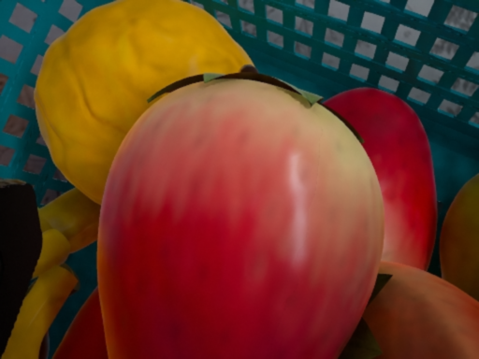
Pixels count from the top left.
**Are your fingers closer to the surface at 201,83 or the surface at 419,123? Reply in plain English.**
My pick is the surface at 201,83.

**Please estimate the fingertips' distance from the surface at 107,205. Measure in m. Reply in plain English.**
0.031 metres, roughly.

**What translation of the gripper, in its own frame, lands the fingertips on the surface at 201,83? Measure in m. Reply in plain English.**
Go 0.011 metres left, 0.017 metres up and 0.019 metres forward.

